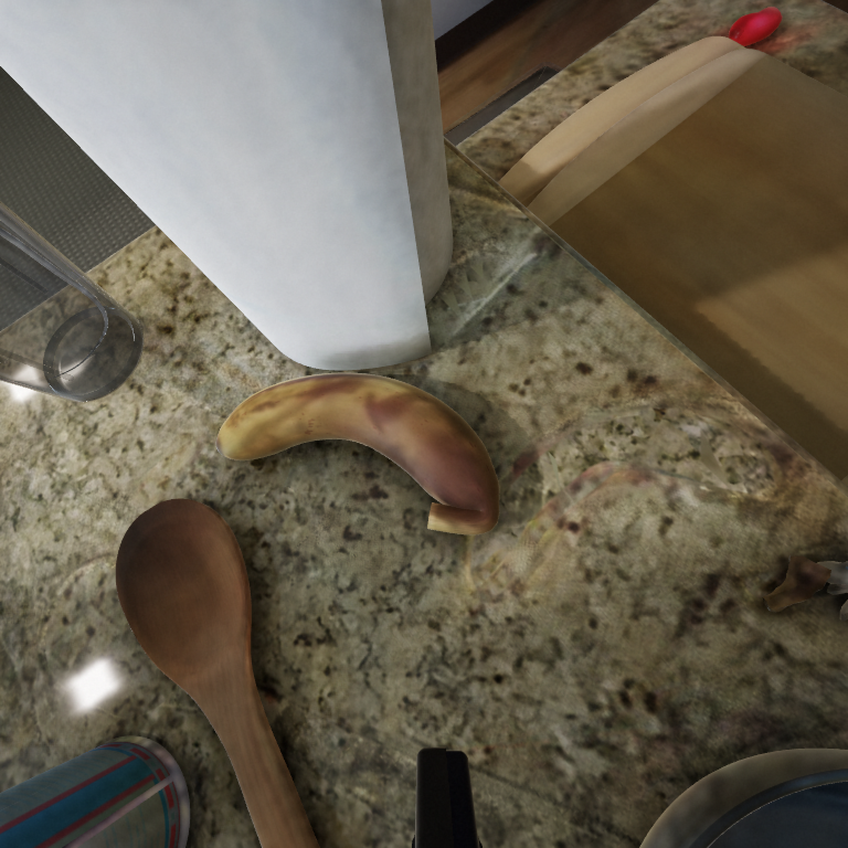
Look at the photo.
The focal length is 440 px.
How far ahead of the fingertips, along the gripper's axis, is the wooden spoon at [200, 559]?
13.9 centimetres more.
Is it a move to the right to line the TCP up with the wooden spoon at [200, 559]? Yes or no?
No.
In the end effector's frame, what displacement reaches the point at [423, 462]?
Move 0.4 centimetres left, 6.7 centimetres up and 11.6 centimetres forward.
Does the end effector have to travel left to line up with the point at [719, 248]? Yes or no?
No.
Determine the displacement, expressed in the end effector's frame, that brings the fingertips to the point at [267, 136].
The hand-frame displacement from the fingertips to the point at [267, 136] is 4.7 centimetres left, 16.4 centimetres up and 2.0 centimetres forward.
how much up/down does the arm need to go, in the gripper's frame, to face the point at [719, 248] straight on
Nudge it 22.9 centimetres up.
